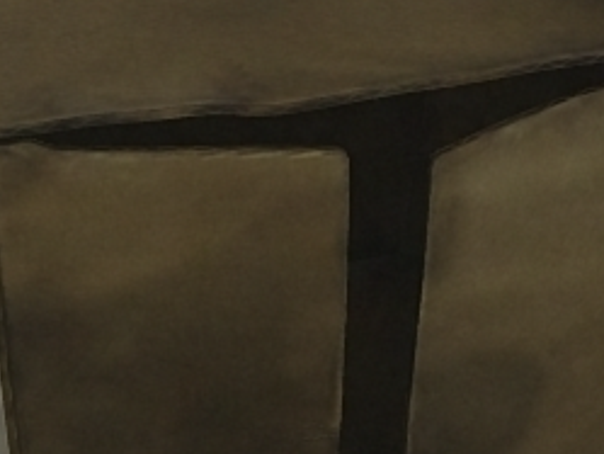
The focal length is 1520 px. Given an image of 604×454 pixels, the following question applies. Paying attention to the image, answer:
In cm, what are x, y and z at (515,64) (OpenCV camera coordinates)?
(2.1, -1.6, 15.3)

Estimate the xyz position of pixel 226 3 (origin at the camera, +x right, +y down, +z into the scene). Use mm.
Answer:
(-8, -24, 162)

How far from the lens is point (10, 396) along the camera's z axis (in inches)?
5.98

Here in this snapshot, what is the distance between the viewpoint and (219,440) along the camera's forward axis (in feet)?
0.54

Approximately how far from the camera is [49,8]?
0.519ft

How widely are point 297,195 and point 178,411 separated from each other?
2.7cm

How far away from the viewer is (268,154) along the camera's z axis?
0.484ft

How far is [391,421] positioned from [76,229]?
0.10m

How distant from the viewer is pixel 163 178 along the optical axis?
5.67 inches

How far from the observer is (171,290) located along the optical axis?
0.15m

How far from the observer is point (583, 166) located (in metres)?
0.16

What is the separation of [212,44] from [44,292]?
0.100 feet

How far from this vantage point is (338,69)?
0.497 feet

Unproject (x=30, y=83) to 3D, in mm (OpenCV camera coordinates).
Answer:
(-26, -14, 143)

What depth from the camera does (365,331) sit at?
245 millimetres
